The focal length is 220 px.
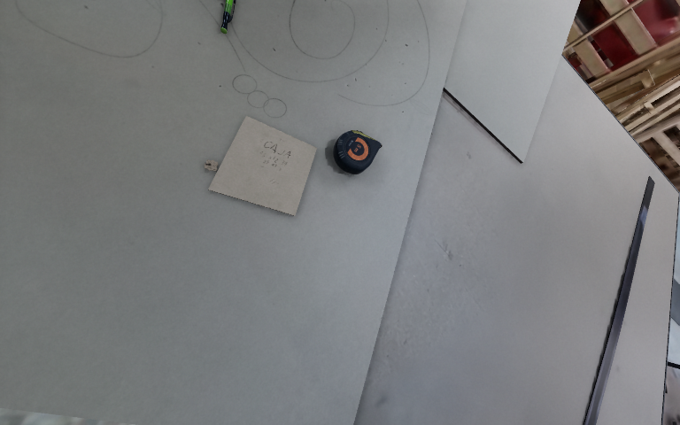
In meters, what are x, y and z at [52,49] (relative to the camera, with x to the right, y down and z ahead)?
(-0.343, -0.195, 0.265)

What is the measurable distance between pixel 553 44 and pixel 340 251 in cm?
93.7

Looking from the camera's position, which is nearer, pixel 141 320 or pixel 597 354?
pixel 141 320

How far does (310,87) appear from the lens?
1.222ft

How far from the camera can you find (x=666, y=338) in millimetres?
617

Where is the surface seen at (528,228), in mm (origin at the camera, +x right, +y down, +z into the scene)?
(436, 38, 513)

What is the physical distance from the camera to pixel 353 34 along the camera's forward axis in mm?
421

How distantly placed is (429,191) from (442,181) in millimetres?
42

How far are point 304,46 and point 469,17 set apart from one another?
1.558ft

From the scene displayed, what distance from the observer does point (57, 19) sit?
0.27 meters

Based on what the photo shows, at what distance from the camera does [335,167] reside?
36.4 cm

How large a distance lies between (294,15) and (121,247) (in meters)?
0.44

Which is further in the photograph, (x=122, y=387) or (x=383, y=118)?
(x=383, y=118)

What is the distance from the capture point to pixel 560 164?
597mm

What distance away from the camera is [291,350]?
0.983 ft

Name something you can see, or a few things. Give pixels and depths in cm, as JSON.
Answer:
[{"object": "cardboard scrap", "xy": [276, 154], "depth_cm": 33.2}, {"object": "light grey board", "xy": [508, 97], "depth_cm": 56.0}, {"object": "long dark metal straightedge", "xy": [603, 377], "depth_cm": 50.1}]

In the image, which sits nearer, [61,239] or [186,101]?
[61,239]

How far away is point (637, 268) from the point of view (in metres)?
0.63
